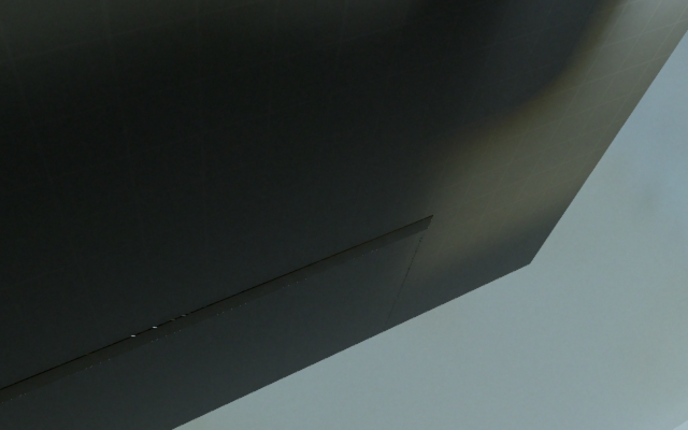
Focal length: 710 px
Need depth of the surface at [393, 304] from the camera. Use metres. Number only. 2.85
